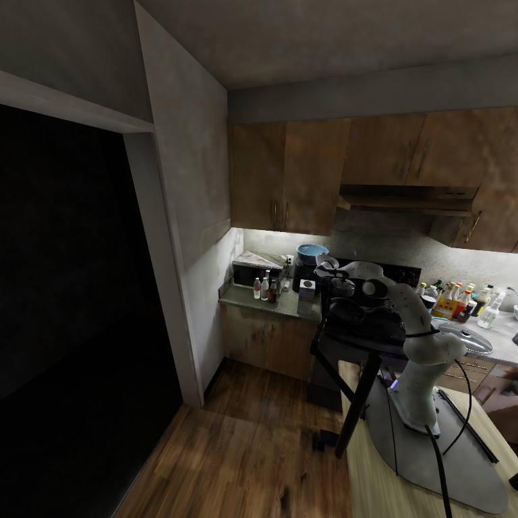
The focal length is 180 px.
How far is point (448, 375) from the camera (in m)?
1.232
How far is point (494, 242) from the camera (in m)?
1.150
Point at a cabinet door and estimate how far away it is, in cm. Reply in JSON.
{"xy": [254, 343], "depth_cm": 172.2}
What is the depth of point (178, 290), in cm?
109.2
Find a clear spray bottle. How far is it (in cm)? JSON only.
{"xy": [485, 322], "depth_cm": 133.3}
